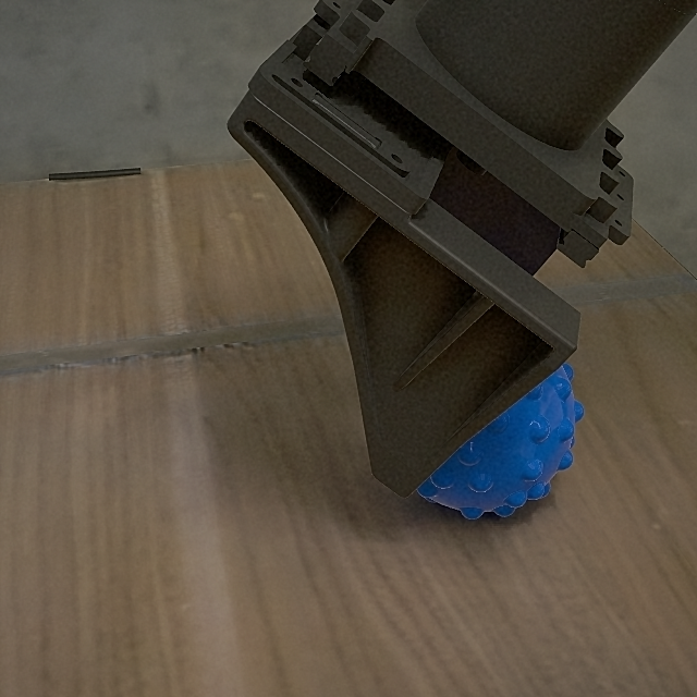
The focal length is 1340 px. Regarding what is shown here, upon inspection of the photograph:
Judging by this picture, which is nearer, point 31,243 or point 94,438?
point 94,438

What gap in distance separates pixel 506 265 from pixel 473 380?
36mm

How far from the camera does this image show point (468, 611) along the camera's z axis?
36.8 centimetres

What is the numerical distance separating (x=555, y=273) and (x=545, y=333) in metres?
0.256

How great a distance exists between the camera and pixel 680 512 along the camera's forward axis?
40.7 cm

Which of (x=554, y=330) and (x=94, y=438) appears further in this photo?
(x=94, y=438)

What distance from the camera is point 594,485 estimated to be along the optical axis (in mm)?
423

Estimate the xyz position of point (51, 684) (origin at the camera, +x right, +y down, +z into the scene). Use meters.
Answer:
(-0.077, 0.087, 0.348)

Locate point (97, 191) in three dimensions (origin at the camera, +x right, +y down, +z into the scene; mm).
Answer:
(-131, -82, 699)

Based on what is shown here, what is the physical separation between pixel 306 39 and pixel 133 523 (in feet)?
0.535

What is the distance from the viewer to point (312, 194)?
1.087 ft

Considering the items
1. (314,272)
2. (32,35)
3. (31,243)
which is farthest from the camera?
(32,35)

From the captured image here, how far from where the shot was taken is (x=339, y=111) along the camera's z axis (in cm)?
32.3

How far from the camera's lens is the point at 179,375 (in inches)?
19.86

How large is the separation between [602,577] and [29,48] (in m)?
0.457

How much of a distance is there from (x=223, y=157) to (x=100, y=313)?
0.674 feet

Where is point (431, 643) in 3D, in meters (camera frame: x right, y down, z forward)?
(0.022, 0.078, 0.356)

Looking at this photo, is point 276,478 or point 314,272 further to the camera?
point 314,272

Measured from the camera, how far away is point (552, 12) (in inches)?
12.73

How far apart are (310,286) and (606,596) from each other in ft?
0.788

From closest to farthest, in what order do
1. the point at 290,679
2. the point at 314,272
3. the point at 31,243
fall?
the point at 290,679 < the point at 314,272 < the point at 31,243

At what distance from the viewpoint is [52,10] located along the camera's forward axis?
2.276 feet

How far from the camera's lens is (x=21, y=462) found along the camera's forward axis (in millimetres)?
451
